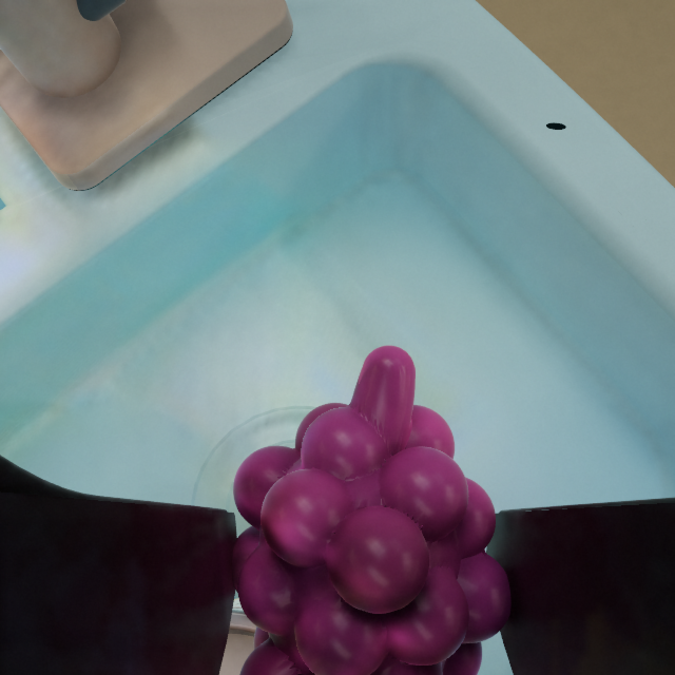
What's the range from the camera to point [403, 594]?
Answer: 8.3 cm.
What's the range from the camera to point [161, 53]?
Answer: 19.1 cm.
What's the range from the camera to the purple grapes at [377, 576]?
Answer: 8.2 cm.
What's the range from the camera to point [469, 79]?
Answer: 19.3 cm.
What's the range from the camera to point [213, 237]?
Answer: 21.9 cm.
What's the range from the camera to point [556, 271]?
Answer: 21.1 cm.
Depth of point [551, 408] from the viewer?
Answer: 22.7 cm.
Roughly how far is the purple grapes at [377, 576] from point [161, 53] in the actual scene?
Answer: 15.9 cm.
